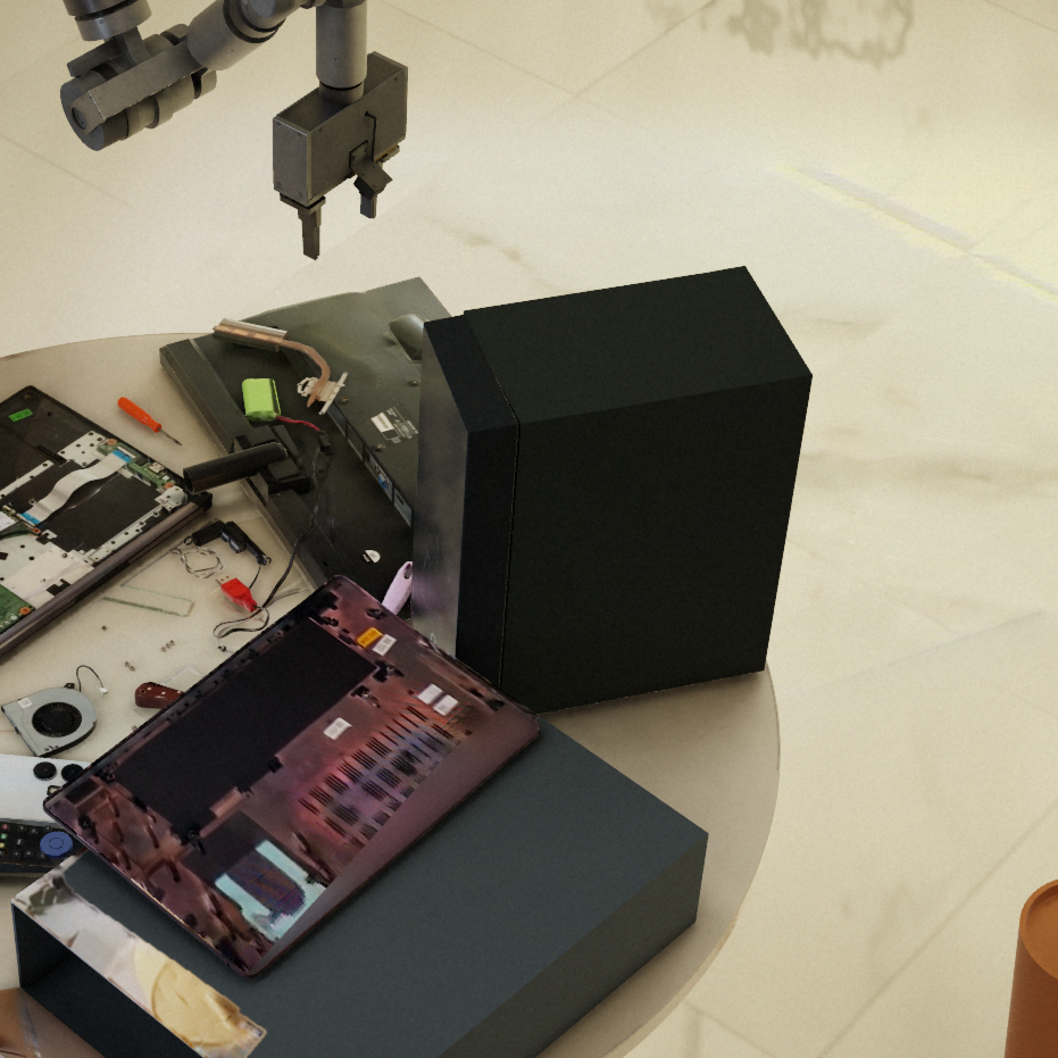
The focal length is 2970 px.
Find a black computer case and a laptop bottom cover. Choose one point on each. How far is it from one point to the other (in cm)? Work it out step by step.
Black computer case: pixel (626, 439), depth ≈ 242.6 cm
Laptop bottom cover: pixel (221, 841), depth ≈ 235.6 cm
Gap in the image plane ≈ 46.0 cm
Depth gap = 242.6 − 235.6 = 7.0 cm
Straight-line distance = √(gap in the image plane² + depth gap²) = √(46.0² + 7.0²) = 46.5 cm
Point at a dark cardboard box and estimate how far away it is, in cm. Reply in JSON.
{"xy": [477, 905], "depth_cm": 234.0}
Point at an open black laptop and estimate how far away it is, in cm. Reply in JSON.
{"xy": [60, 488], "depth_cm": 279.0}
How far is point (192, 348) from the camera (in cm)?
292.7
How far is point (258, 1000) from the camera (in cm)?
226.4
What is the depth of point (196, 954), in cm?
229.3
